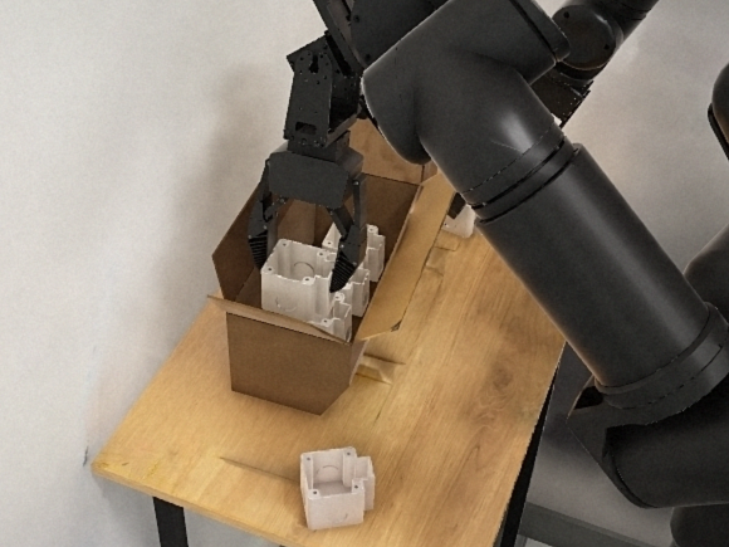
1. Okay, the white junction box seen at (301, 274) versus the point at (415, 130): which one's closer to the camera?
The point at (415, 130)
2. Okay, the point at (508, 91) versus the point at (391, 283): which one's closer to the camera?
The point at (508, 91)
3. I want to know how far the point at (705, 478) is from the white junction box seen at (301, 274).
53.4 centimeters
4. Say whether the point at (561, 33) is located less than 100 centimeters from the camera that shot this.
Yep
